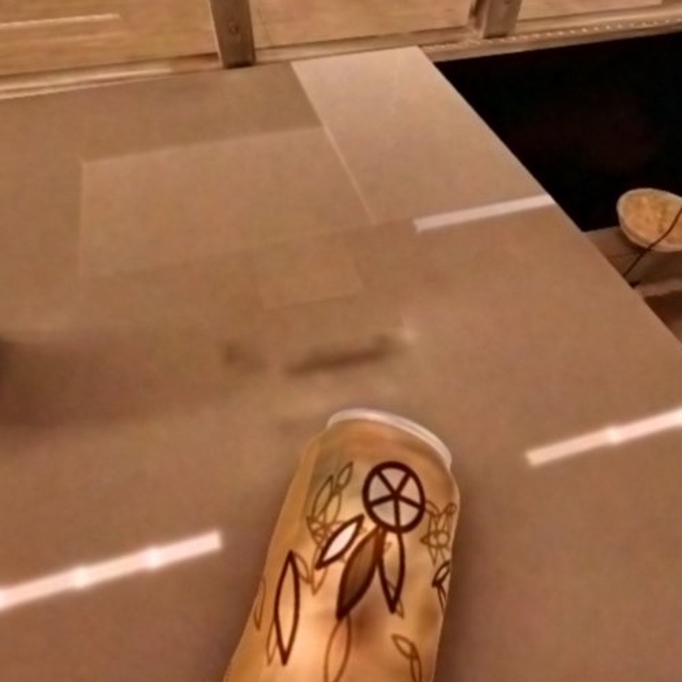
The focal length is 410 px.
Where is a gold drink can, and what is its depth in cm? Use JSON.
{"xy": [315, 655], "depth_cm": 11.0}
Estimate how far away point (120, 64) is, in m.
0.574
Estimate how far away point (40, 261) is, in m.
0.274
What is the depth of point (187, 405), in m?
0.218
